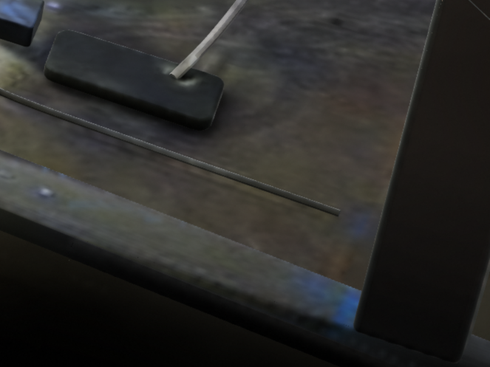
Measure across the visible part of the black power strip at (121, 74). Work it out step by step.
Actual size: about 14.8 cm
Edge pixels: (50, 51), (218, 107)
Size in pixels = sqrt((218 - 50)^2 + (107 - 51)^2) = 177 px
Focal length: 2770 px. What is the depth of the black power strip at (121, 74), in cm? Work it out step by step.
Distance = focal length * actual size / size in pixels = 2770 * 14.8 / 177 = 231.6 cm
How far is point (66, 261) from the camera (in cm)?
205.9
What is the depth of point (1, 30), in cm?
231.6
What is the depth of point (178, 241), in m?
2.038
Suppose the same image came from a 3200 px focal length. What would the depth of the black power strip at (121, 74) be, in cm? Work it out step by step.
Distance = focal length * actual size / size in pixels = 3200 * 14.8 / 177 = 267.6 cm
